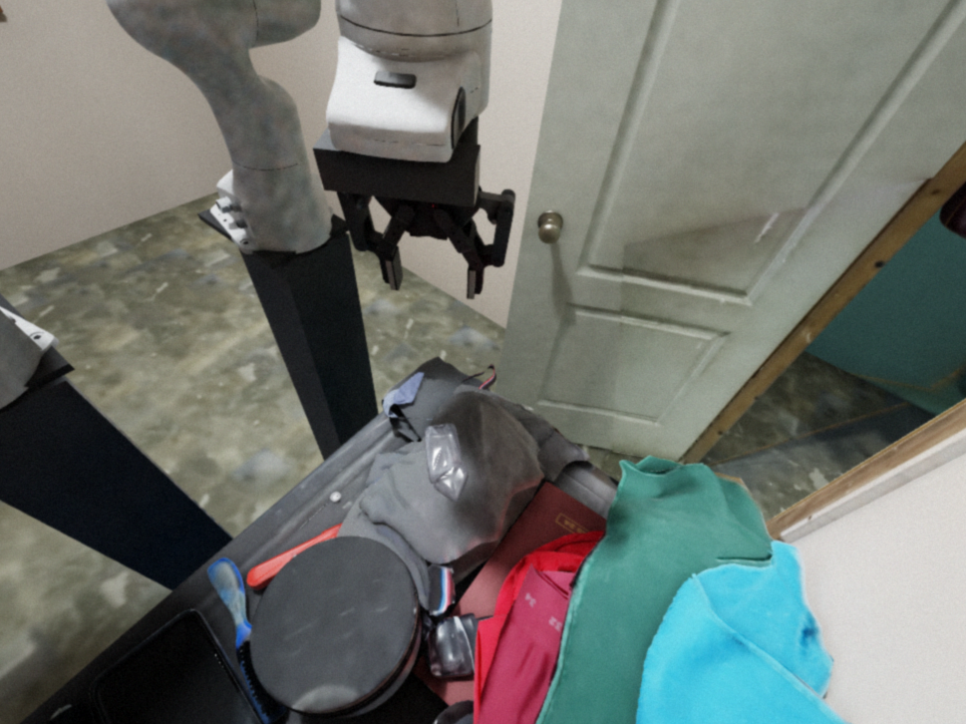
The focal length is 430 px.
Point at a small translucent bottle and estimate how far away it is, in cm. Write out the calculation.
Position in the image: (444, 449)
Edge pixels: (439, 424), (453, 501)
Size in the image = √((453 − 439)² + (501 − 424)²) = 78 px
Actual size ≈ 8.4 cm
Distance = focal length × actual size / size in the image = 430 × 8.4 / 78 = 46.3 cm
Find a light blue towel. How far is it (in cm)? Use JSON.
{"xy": [737, 642], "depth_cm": 31.2}
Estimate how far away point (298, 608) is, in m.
0.320
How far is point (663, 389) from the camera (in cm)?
151.0
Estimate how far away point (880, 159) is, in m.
0.887
